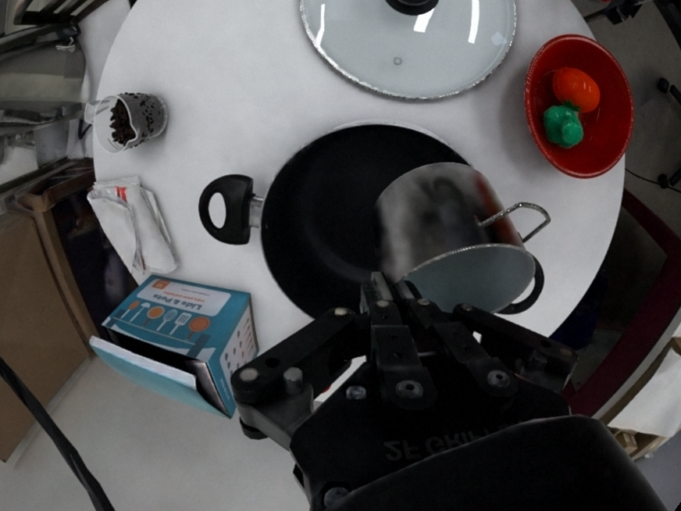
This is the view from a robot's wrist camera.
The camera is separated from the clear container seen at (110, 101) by 27.9 centimeters.
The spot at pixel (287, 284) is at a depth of 34.6 centimeters.
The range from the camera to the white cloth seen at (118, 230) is 40.4 centimeters.
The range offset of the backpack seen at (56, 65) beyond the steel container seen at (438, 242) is 25.5 centimeters.
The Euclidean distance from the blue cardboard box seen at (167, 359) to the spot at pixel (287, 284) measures 22.6 centimeters.
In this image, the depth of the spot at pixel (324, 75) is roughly 30.3 centimeters.
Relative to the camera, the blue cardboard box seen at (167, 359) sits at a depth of 36.8 centimeters.
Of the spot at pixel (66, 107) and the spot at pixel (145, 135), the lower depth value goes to the spot at pixel (145, 135).
